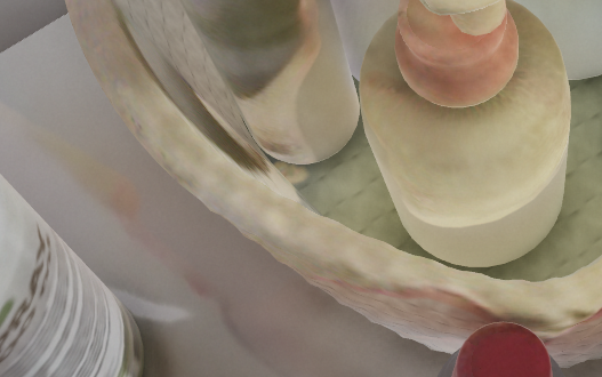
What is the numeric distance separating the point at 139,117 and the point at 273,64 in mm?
36

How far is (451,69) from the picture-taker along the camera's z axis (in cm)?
27.5

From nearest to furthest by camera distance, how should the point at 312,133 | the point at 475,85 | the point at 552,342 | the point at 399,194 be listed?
the point at 475,85 → the point at 552,342 → the point at 399,194 → the point at 312,133

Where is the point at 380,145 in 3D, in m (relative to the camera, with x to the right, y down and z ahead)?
(0.019, -0.010, 0.303)

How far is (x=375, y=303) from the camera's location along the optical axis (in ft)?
1.03

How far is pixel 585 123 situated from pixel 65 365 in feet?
0.54

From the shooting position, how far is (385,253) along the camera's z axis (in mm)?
297

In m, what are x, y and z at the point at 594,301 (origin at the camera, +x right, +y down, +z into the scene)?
(0.066, 0.026, 0.285)

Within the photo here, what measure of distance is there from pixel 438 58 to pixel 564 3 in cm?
7.6

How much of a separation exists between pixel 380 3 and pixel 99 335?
4.37 inches

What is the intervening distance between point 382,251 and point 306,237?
0.02 m

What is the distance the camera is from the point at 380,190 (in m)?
0.37

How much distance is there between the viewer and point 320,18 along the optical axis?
317mm

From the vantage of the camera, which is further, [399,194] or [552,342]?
[399,194]

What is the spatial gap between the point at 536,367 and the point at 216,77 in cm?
15.7

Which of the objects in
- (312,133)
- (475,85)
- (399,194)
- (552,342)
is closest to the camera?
(475,85)

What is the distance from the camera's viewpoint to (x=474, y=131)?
291 mm

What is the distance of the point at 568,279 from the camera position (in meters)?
0.29

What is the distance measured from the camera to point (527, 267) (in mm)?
358

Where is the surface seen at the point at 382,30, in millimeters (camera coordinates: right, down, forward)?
(20, -39, 308)

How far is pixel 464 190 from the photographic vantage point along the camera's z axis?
301 millimetres

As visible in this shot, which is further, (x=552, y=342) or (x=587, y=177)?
(x=587, y=177)
